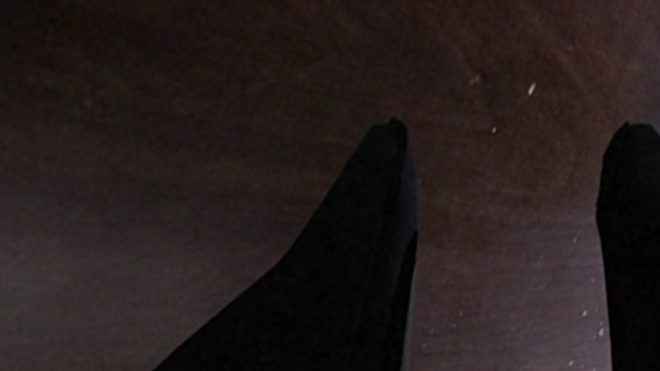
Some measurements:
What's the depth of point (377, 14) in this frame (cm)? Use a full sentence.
The distance between the lens and point (377, 14) is 17.3 cm.
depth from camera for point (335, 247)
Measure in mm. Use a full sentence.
The camera sees point (335, 247) at a depth of 73 mm.
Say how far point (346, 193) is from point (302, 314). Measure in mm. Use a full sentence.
The distance from point (346, 193) to point (302, 314) is 21 mm.
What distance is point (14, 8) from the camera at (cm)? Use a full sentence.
In camera coordinates, point (14, 8) has a depth of 11.5 cm.
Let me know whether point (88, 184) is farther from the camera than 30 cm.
Nope.
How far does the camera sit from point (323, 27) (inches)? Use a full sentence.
The camera sees point (323, 27) at a depth of 6.4 in.
